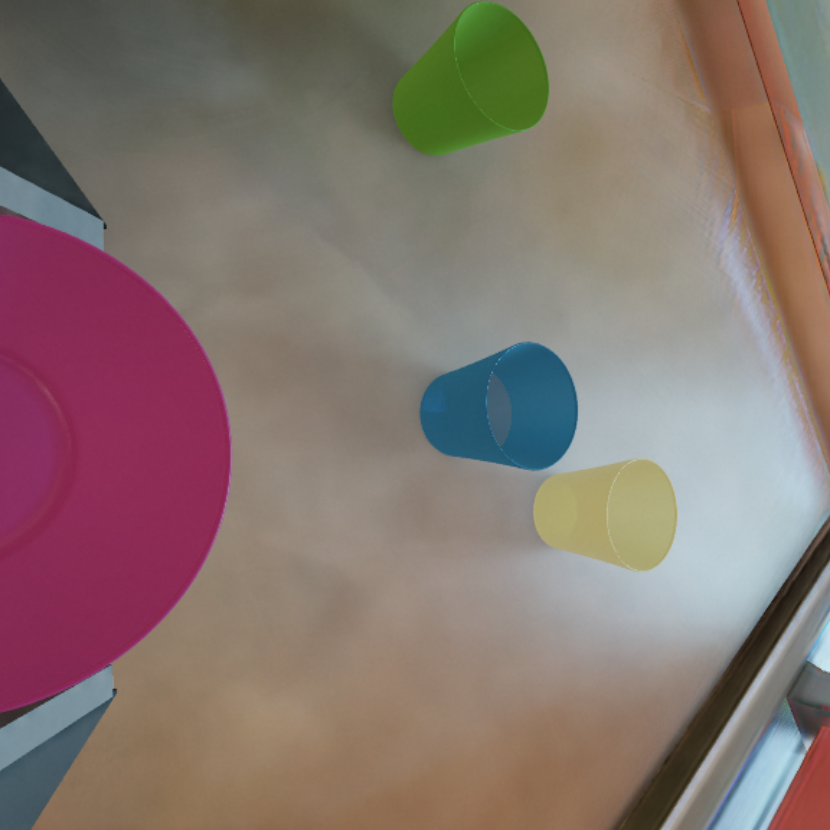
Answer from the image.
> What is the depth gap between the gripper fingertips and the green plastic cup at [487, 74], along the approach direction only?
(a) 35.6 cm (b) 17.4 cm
a
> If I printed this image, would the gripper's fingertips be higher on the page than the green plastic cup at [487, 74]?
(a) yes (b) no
b
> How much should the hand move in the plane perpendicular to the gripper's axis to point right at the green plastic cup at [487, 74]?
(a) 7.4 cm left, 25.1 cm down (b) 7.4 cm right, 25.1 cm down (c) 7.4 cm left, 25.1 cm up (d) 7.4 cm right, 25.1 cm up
d
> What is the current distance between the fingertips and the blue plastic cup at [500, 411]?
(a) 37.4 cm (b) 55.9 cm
a
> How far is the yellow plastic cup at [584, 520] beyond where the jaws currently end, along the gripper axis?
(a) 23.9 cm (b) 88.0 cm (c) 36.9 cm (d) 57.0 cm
c
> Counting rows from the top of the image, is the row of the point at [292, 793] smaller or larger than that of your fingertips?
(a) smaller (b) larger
b
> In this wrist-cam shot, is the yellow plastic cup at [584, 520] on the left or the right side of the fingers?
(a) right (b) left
a
